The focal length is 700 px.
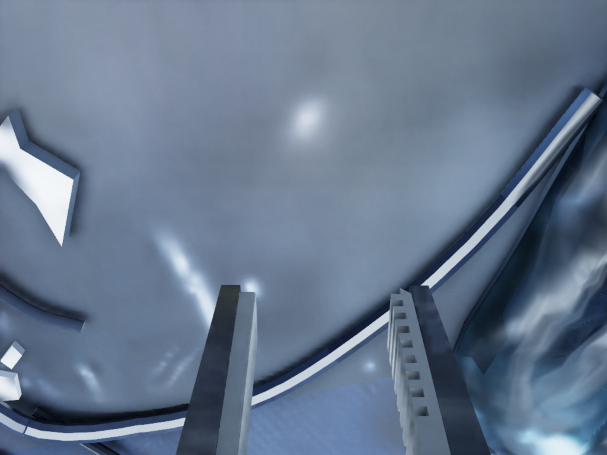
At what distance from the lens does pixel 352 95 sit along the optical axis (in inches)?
7.52

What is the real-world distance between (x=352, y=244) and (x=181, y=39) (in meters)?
0.078

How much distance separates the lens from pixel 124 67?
0.188 metres

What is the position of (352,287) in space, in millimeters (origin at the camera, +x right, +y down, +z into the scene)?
(16, 19, 220)

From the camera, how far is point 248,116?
7.64 inches

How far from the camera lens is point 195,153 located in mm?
199

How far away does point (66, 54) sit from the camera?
0.611 ft

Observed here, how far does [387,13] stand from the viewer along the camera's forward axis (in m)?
0.181

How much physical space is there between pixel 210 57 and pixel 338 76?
0.114ft

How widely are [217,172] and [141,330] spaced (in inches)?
2.47

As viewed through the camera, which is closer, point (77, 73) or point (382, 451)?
point (77, 73)

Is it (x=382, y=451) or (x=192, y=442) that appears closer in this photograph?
(x=192, y=442)

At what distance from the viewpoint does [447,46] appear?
0.185 metres

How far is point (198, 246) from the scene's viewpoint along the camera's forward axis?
0.213 metres

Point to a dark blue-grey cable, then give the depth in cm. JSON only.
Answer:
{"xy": [43, 316], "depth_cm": 21.9}

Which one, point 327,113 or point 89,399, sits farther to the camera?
point 89,399

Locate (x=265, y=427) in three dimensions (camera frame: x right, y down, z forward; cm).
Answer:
(-1.3, 7.1, 24.7)

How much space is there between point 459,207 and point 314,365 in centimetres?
6.9
